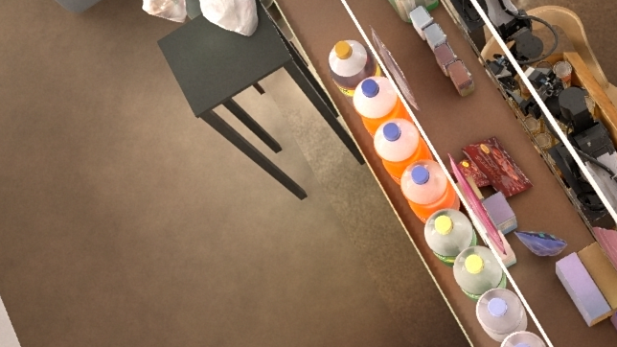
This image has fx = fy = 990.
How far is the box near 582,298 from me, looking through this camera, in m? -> Roughly 1.85 m
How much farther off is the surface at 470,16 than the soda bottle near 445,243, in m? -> Roughly 0.96 m
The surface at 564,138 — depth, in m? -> Roughly 1.68 m
